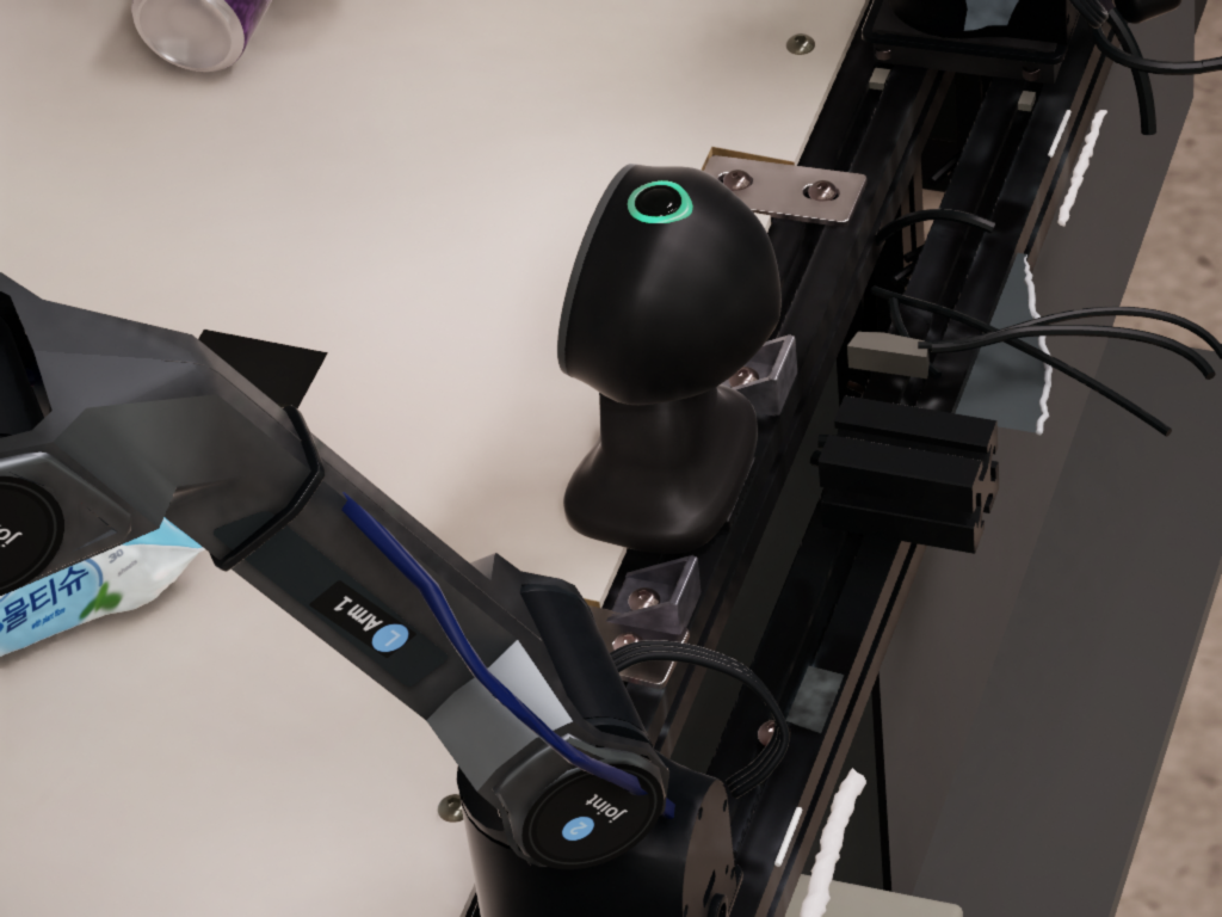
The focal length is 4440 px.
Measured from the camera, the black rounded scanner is 174 cm away.
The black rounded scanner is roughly 7 cm across.
